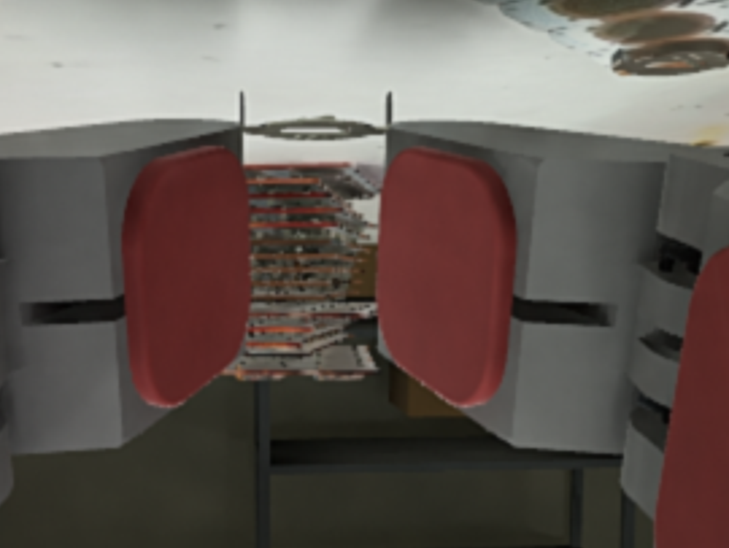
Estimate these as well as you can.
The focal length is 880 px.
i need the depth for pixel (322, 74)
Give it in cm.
It's 19.1 centimetres away.
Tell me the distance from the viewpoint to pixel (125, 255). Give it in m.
It's about 0.098 metres away.
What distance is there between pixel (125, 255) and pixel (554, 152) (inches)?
It comes to 2.0 inches.
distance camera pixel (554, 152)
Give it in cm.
10.3 centimetres from the camera.
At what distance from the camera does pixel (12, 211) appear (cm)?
9.2 centimetres from the camera.
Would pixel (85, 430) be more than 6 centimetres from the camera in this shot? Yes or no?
Yes
